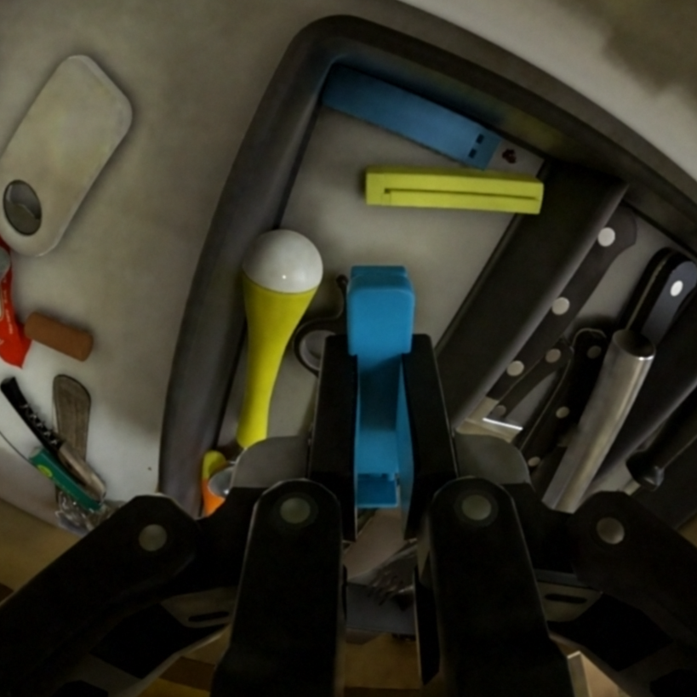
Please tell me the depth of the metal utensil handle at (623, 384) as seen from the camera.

Depth: 15.7 centimetres.

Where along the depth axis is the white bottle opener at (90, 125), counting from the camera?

14.0 centimetres.

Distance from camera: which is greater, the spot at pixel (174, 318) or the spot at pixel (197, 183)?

The spot at pixel (174, 318) is deeper.

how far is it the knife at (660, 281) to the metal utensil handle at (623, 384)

Roughly 4.8 centimetres in a straight line.

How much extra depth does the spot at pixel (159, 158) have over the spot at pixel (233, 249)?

Around 2.4 centimetres, I think.

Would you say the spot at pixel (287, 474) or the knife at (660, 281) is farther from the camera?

The knife at (660, 281) is farther.

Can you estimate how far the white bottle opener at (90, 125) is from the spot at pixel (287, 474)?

About 16.4 centimetres apart.

